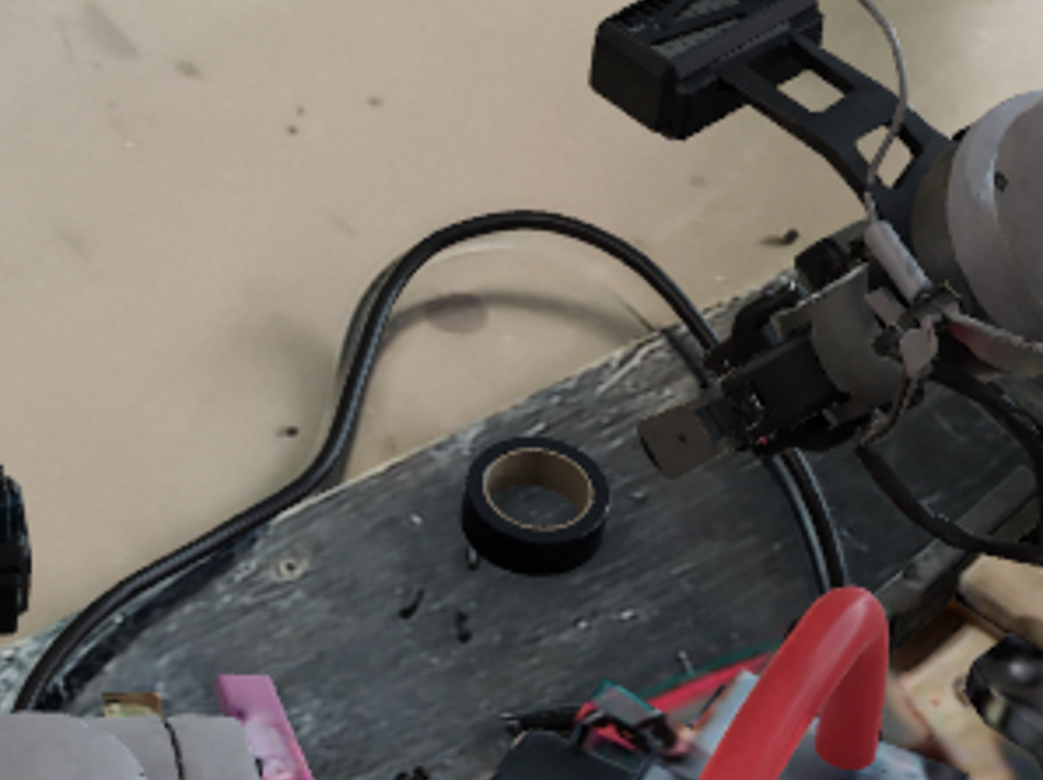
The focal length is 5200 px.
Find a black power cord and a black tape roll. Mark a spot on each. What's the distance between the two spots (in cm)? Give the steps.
Black power cord: pixel (208, 540), depth ≈ 168.5 cm
Black tape roll: pixel (491, 470), depth ≈ 171.6 cm
Gap in the image plane ≈ 9.3 cm
Depth gap = 171.6 − 168.5 = 3.1 cm
Straight-line distance = √(gap in the image plane² + depth gap²) = √(9.3² + 3.1²) = 9.8 cm
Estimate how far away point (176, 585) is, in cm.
168.1
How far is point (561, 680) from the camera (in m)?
1.674
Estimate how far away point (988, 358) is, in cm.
148.8
